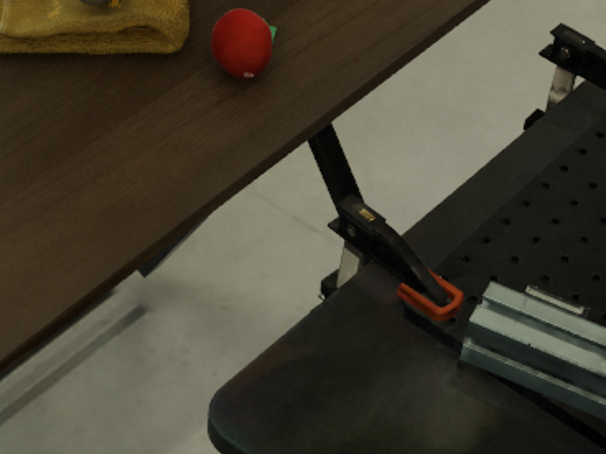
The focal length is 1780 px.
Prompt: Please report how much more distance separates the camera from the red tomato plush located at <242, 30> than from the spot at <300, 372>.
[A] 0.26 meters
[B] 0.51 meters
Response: [A] 0.26 meters

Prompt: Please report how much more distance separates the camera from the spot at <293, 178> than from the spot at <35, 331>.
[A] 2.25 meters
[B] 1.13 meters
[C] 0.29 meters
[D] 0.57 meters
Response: [B] 1.13 meters

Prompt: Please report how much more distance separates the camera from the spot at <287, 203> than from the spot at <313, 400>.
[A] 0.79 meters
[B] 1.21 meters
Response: [B] 1.21 meters

